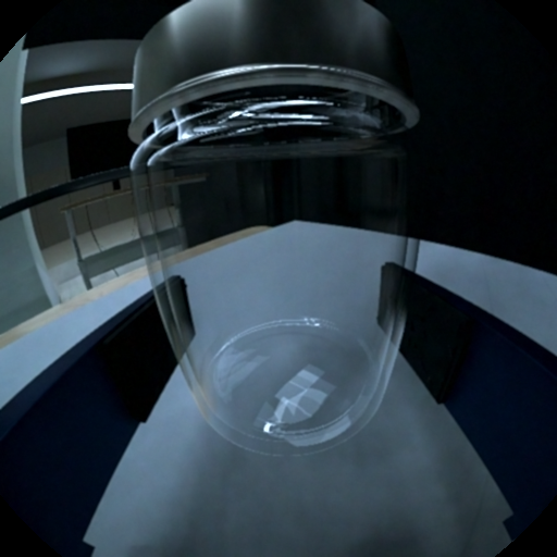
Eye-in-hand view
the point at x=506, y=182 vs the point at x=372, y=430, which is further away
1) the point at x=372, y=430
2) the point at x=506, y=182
2

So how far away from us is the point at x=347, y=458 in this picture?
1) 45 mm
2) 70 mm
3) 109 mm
2

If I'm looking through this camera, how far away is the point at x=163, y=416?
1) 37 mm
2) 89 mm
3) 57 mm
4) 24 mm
2

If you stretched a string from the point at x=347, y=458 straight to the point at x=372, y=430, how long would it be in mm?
16 mm.

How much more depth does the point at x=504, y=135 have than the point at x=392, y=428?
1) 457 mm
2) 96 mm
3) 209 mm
1

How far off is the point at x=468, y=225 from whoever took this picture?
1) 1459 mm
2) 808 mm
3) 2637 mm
2

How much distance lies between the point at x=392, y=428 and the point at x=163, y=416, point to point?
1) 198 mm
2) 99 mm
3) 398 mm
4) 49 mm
2

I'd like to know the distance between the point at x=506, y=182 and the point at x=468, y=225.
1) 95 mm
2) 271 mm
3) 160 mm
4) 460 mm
2

